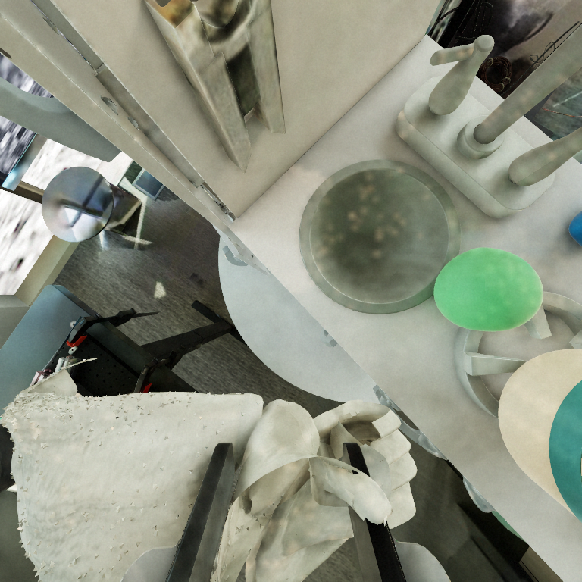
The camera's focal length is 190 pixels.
[INFO] the spot at (508, 318) depth from viewpoint: 13.6 centimeters
[INFO] the sink basin at (357, 259) camera depth: 26.3 centimeters
[INFO] which farther the spot at (64, 123) vs the spot at (404, 367): the spot at (404, 367)
[INFO] camera depth of the spot at (271, 96): 11.1 centimeters
[INFO] estimated 3D distance, the sink basin at (357, 259) to the spot at (271, 96): 19.7 centimeters
